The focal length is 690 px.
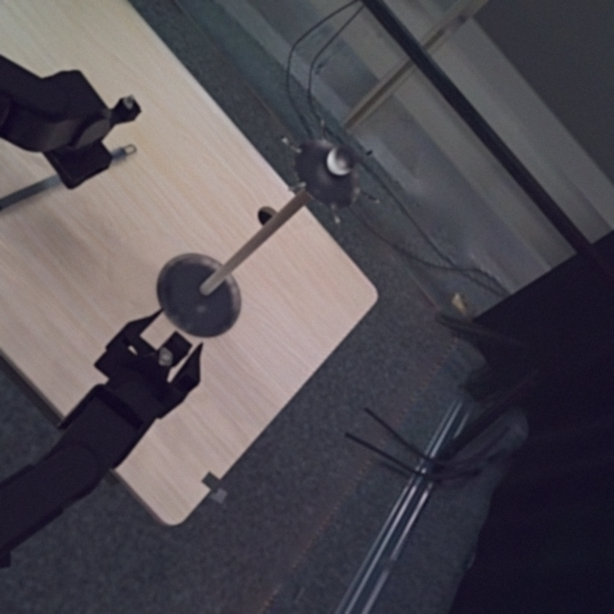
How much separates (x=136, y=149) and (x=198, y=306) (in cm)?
29.2

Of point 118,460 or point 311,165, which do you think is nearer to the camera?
point 118,460

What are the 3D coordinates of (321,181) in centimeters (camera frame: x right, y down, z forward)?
(1.6, -14.3, 79.5)

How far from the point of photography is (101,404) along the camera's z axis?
0.723 m

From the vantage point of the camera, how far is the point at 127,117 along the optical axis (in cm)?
92.8

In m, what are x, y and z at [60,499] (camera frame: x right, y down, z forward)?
(-0.229, 0.178, 0.644)

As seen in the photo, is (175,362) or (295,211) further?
(295,211)

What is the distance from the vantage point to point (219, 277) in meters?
1.052

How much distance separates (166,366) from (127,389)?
4.7cm

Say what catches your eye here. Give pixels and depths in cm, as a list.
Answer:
- pole stand [323,177]: 79.8 cm
- long utensil [3,203]: 99.9 cm

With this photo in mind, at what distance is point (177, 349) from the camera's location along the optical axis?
716 millimetres

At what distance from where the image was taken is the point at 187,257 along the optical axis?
3.709ft

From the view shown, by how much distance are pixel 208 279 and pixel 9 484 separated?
547 mm

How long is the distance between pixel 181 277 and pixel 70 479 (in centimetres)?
49.1

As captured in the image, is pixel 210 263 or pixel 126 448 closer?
pixel 126 448

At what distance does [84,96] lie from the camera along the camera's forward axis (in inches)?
31.50

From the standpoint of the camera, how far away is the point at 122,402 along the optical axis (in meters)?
0.739

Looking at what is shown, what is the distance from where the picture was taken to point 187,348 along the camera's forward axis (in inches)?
28.51
